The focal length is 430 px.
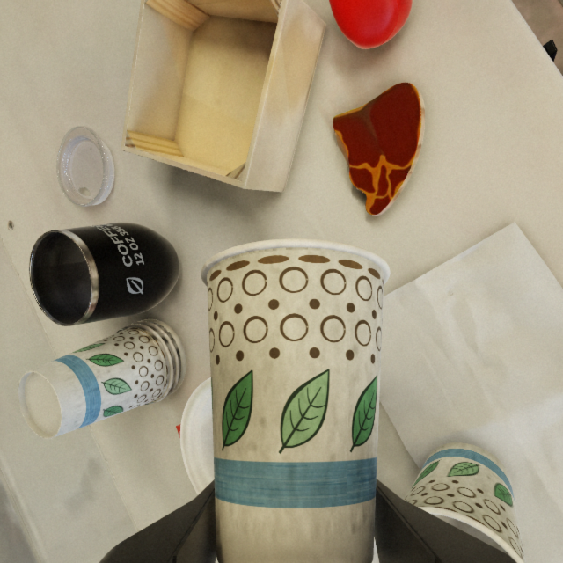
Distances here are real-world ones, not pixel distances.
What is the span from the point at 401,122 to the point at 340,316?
0.201 meters

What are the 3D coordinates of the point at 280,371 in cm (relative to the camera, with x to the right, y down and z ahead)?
(0.0, 3.3, 15.5)

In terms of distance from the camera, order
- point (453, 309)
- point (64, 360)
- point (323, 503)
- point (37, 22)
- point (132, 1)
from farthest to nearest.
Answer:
point (37, 22) > point (132, 1) > point (64, 360) > point (453, 309) > point (323, 503)

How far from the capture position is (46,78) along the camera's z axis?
0.494m

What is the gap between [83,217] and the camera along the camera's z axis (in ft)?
1.633

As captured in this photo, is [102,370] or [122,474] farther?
[122,474]

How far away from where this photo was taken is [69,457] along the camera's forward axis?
20.33 inches

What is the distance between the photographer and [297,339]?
0.157m

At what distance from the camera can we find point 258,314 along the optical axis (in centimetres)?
16.2

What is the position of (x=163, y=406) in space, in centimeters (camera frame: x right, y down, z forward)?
(-13.3, 14.1, 48.0)

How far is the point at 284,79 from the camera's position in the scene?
0.309 meters

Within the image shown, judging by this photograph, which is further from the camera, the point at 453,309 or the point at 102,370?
the point at 102,370

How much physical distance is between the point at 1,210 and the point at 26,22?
0.233 metres

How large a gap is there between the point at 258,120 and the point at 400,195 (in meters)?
0.120

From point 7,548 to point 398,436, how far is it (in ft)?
1.354

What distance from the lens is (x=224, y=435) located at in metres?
0.162

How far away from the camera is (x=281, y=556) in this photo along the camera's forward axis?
0.139 meters
